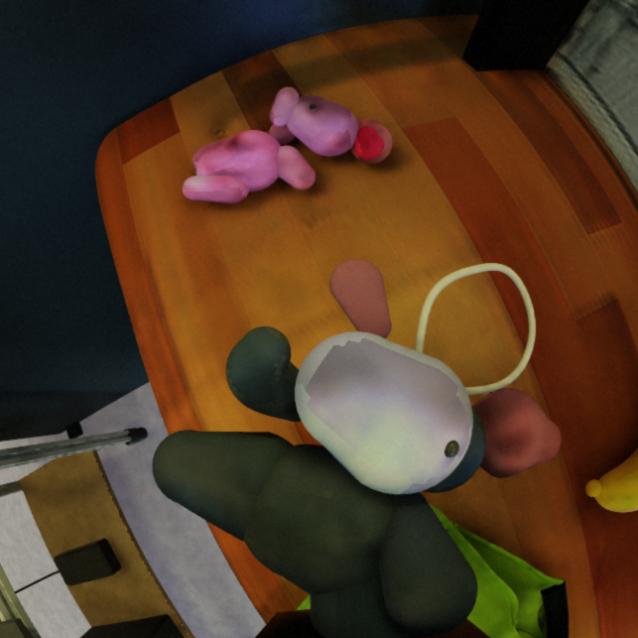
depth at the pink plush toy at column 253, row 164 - 12.0 centimeters.
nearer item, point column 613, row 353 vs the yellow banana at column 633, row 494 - The yellow banana at column 633, row 494.
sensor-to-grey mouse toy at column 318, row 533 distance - 4.8 centimeters.
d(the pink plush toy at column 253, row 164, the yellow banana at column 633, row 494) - 18.4 centimeters.
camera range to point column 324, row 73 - 15.2 centimeters.
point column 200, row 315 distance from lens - 13.0 centimeters.
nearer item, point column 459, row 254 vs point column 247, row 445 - Point column 247, row 445.
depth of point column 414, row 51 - 15.4 centimeters.
